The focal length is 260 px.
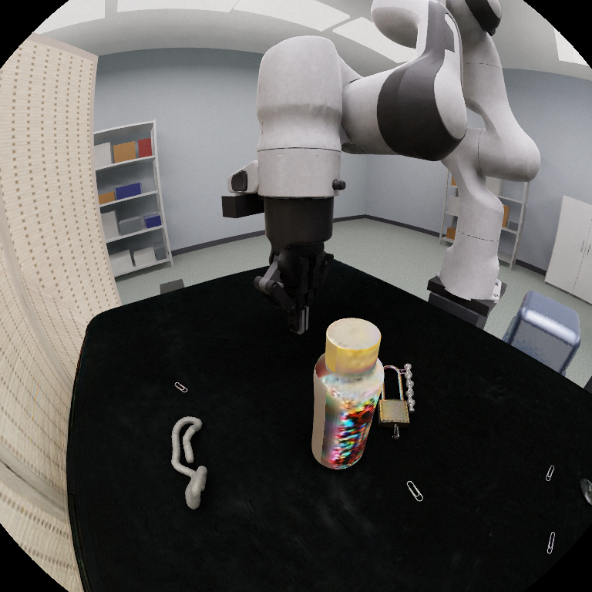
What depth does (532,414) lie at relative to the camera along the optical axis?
23.1 cm

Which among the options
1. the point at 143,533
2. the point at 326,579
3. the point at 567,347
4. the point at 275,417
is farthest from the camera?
the point at 567,347

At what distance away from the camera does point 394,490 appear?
195 mm

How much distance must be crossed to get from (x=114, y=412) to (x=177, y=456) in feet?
0.448

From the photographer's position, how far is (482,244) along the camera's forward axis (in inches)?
17.44

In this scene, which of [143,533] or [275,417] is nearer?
[143,533]

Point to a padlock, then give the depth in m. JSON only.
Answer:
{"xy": [390, 412], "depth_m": 0.273}

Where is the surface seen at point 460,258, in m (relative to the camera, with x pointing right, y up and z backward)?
(0.370, 0.084, -0.492)

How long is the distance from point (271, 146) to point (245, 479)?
32.8cm

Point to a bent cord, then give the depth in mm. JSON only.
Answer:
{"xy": [195, 482], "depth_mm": 173}

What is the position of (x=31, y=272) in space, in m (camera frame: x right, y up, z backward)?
(-0.789, 0.070, -0.472)

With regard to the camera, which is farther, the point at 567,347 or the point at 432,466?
the point at 567,347

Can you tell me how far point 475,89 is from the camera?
0.294 metres

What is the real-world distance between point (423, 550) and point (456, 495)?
71mm

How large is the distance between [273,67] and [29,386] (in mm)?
732

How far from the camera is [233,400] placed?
316 mm

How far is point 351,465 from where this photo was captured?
0.733 ft

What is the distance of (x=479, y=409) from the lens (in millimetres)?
265

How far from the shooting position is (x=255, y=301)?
1.817 feet
